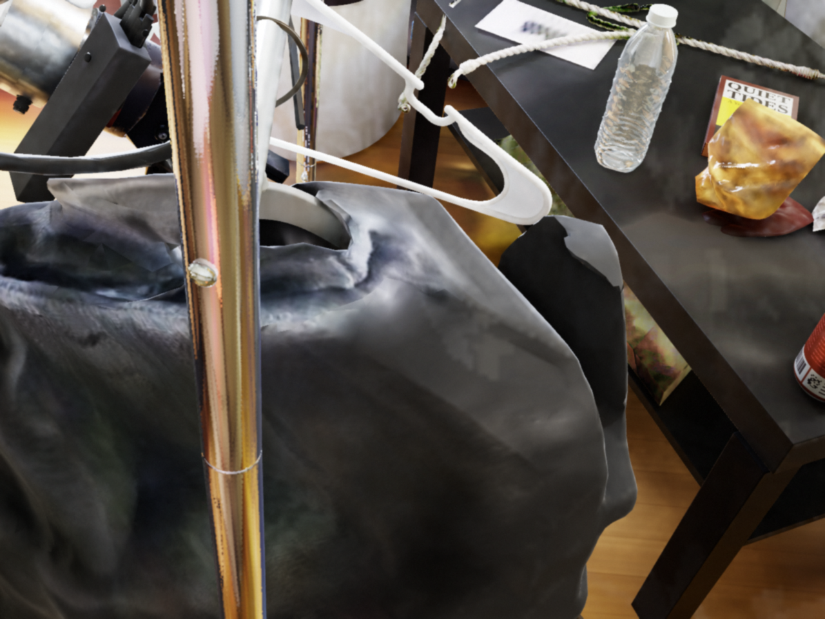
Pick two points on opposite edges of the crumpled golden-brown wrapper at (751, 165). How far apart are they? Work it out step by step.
Physical size ≈ 12.2 cm
Opposite edges: (717, 208), (790, 118)
Size in the image = √((790 - 717)² + (208 - 118)²) = 116 px
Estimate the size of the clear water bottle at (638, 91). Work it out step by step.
Physical size ≈ 19.7 cm
Opposite edges: (616, 170), (663, 4)
Size in the image = √((663 - 616)² + (170 - 4)²) = 173 px
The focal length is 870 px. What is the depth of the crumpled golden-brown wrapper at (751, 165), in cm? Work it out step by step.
Distance = focal length × physical size / size in the image = 870 × 12.2 / 116 = 91.5 cm
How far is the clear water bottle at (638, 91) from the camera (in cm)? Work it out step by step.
Distance = focal length × physical size / size in the image = 870 × 19.7 / 173 = 99.1 cm
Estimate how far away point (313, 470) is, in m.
0.54
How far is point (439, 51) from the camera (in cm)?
138.7
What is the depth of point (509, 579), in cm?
69.0
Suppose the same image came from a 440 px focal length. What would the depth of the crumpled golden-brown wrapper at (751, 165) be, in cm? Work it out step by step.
Distance = focal length × physical size / size in the image = 440 × 12.2 / 116 = 46.3 cm
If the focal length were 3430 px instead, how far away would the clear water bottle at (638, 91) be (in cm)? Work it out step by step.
Distance = focal length × physical size / size in the image = 3430 × 19.7 / 173 = 390.6 cm
